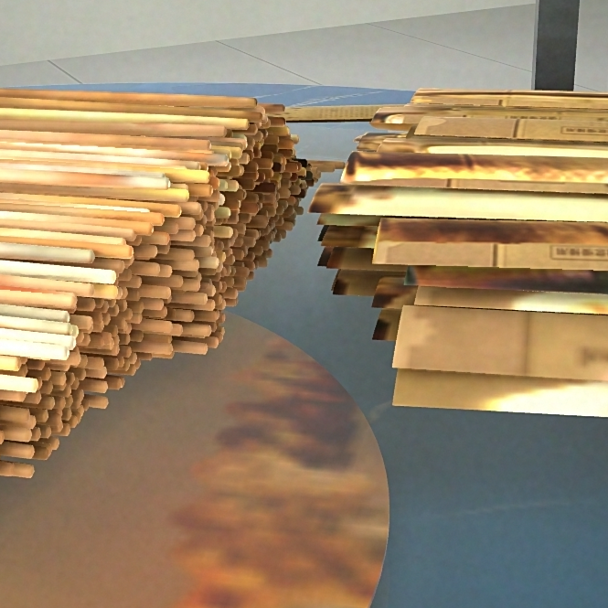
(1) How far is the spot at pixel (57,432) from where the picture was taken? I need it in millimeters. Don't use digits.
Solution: three hundred seventy-nine millimetres
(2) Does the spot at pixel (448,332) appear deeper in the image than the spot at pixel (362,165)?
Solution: no
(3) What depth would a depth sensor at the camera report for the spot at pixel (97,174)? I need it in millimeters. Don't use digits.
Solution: four hundred nineteen millimetres
